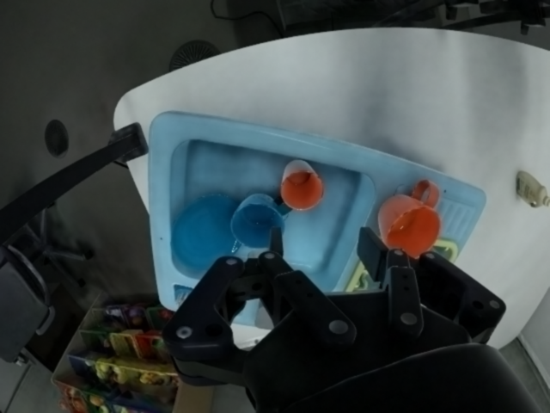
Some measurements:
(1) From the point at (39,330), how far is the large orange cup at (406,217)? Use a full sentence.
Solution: A straight line from the point at (39,330) to the large orange cup at (406,217) would be 165.2 centimeters long.
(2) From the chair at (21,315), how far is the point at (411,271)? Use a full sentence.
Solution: A straight line from the chair at (21,315) to the point at (411,271) would be 157.6 centimeters long.
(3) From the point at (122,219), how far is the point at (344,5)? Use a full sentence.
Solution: A straight line from the point at (122,219) to the point at (344,5) would be 133.2 centimeters long.
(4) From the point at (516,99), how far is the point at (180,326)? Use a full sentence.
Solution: A straight line from the point at (516,99) to the point at (180,326) would be 52.9 centimeters long.
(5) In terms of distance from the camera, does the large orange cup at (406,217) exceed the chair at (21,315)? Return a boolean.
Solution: False
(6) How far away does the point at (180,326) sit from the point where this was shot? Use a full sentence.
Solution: The range from the camera to the point at (180,326) is 7.1 centimeters.
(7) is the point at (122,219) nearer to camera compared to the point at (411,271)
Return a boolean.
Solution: False
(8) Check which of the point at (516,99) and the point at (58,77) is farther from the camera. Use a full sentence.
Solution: Depth comparison of the point at (516,99) and the point at (58,77): the farther is the point at (58,77).
